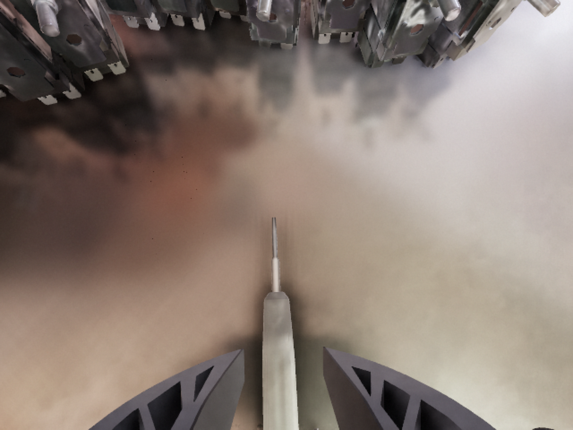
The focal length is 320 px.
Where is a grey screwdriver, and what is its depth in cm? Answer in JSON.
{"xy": [279, 333], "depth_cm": 12.4}
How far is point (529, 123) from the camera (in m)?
0.167
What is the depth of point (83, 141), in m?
0.159
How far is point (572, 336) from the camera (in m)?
0.138
